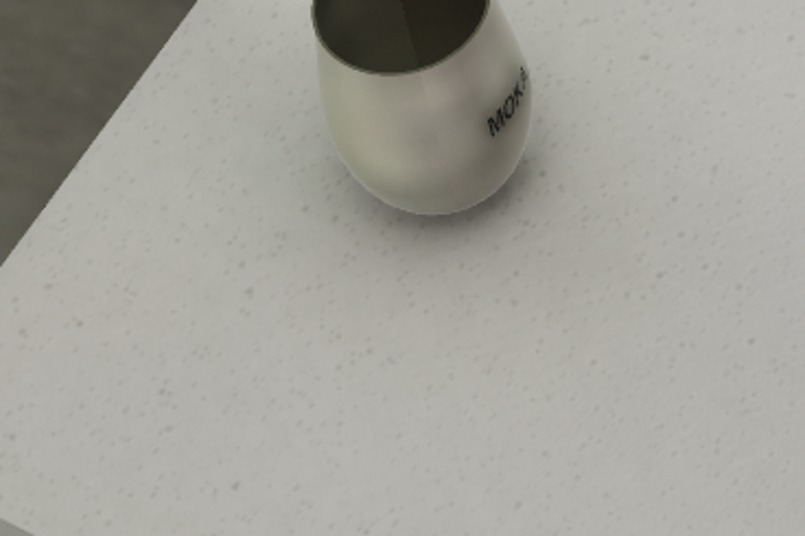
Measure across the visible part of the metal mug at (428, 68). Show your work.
Real span ≈ 8.5 cm
Edges: (321, 105), (518, 39)
Span in pixels = sqrt((518 - 321)^2 + (105 - 39)^2) = 208 px
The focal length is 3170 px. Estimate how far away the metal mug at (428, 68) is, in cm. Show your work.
Depth = focal length * real span / span in pixels = 3170 * 8.5 / 208 = 129.5 cm
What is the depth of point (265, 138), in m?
1.388
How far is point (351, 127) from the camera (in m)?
1.293
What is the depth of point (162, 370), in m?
1.338
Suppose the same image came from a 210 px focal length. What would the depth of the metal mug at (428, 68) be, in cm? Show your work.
Depth = focal length * real span / span in pixels = 210 * 8.5 / 208 = 8.6 cm
